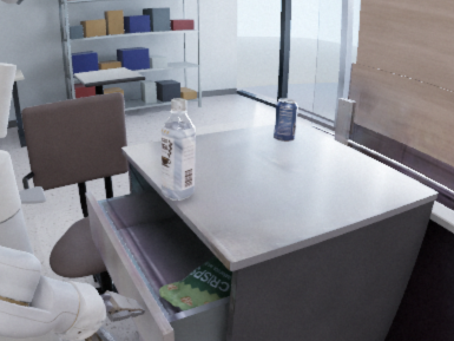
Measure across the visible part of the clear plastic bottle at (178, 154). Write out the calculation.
Actual size ≈ 18.1 cm
Opposite edges: (178, 110), (178, 200)
Size in pixels = 200 - 110 = 90 px
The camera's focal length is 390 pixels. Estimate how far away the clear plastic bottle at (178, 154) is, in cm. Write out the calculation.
Depth = focal length * actual size / size in pixels = 390 * 18.1 / 90 = 78.4 cm
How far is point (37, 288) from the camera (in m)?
0.545
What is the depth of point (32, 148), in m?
1.460
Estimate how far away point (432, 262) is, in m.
0.972
